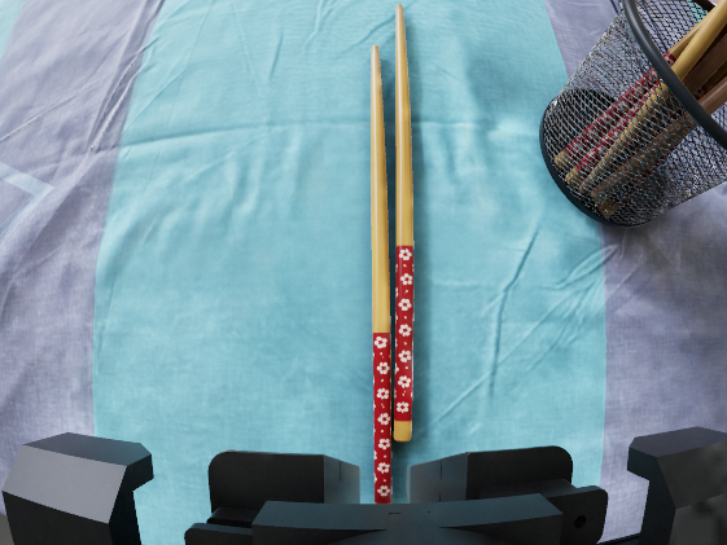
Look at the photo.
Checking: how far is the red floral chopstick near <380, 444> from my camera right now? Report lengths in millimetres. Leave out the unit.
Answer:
164
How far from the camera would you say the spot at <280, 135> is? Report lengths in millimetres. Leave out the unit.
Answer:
179
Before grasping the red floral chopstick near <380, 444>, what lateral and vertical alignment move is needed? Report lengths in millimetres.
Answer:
1 to the left / 12 up
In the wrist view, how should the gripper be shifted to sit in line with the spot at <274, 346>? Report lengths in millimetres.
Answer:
48 to the left / 54 up
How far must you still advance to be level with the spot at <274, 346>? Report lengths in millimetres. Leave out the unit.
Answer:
15
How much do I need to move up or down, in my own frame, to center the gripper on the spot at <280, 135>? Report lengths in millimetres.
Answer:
158 up
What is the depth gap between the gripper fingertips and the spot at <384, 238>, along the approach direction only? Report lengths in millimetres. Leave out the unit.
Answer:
8
